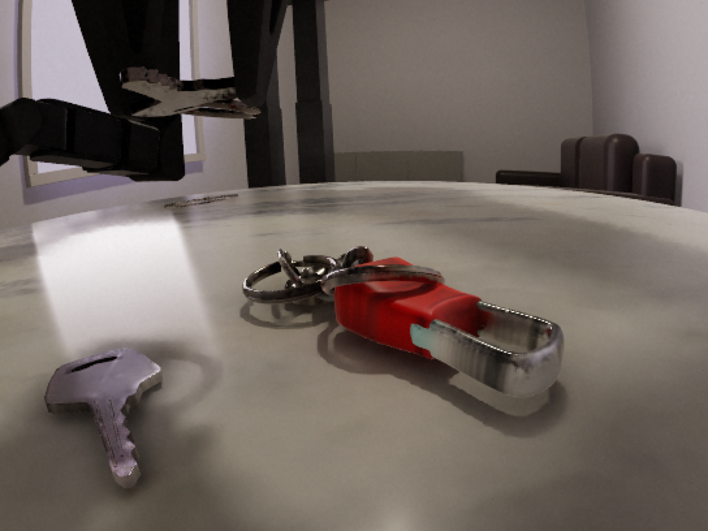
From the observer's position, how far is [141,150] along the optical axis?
0.602m

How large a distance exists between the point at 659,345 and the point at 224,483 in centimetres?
9.6

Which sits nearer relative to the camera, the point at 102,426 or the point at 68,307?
the point at 102,426

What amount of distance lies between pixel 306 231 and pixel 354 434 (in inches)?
6.89

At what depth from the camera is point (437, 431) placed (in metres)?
0.063

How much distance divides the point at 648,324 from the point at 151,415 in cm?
11.7

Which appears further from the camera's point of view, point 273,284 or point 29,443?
point 273,284

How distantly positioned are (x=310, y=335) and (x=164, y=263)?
0.105 meters

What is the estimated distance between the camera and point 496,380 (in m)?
0.066

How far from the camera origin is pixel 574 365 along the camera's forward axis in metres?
0.080

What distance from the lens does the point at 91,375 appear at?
0.074m

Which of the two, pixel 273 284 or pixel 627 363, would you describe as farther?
pixel 273 284

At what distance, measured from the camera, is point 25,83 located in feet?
4.182

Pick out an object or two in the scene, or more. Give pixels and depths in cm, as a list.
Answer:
- loose grey key [111, 397]: 6.7 cm

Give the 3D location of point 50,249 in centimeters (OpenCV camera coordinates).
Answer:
(-19.6, -1.4, 23.6)

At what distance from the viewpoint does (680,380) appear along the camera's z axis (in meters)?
0.069

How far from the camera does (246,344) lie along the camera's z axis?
9.6cm

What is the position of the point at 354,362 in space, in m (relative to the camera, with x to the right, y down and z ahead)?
(0.000, 0.019, 0.086)
